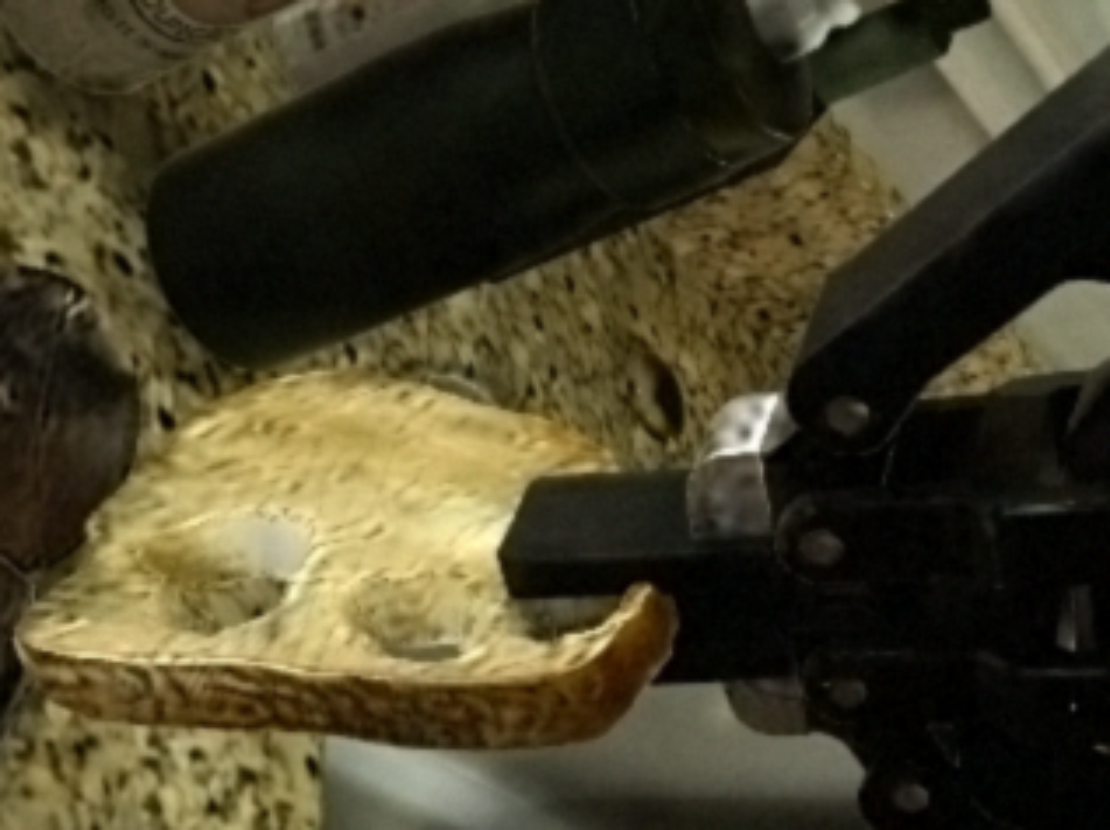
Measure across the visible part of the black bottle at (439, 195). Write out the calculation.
True size ~ 7.0 cm
Edge pixels: (378, 53), (477, 283)
Size in pixels = sqrt((477 - 378)**2 + (283 - 53)**2) = 250 px
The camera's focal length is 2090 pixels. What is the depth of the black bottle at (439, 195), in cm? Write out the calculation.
Distance = focal length * true size / size in pixels = 2090 * 7.0 / 250 = 58.5 cm
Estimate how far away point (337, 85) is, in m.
0.603
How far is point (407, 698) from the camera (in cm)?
26.5
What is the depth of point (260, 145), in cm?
61.1
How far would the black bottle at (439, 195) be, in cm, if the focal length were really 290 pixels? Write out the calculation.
Distance = focal length * true size / size in pixels = 290 * 7.0 / 250 = 8.1 cm
